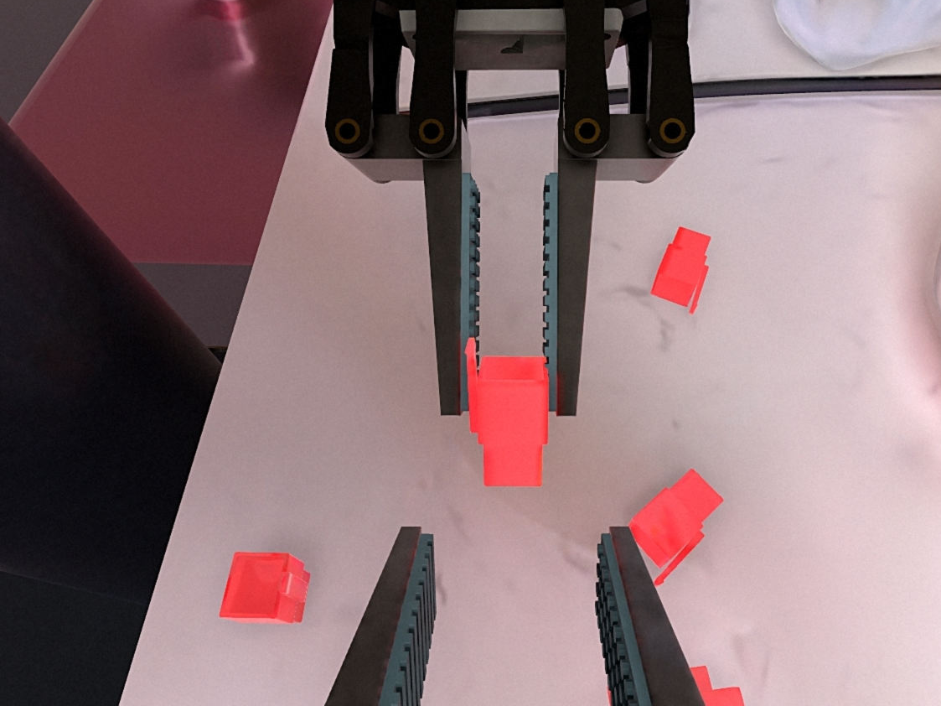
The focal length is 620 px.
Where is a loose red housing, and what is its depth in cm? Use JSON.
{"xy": [689, 262], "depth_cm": 25.9}
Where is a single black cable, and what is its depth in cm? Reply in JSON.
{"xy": [901, 84], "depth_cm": 33.4}
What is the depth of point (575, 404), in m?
0.152
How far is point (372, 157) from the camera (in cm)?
15.2
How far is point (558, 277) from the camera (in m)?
0.152
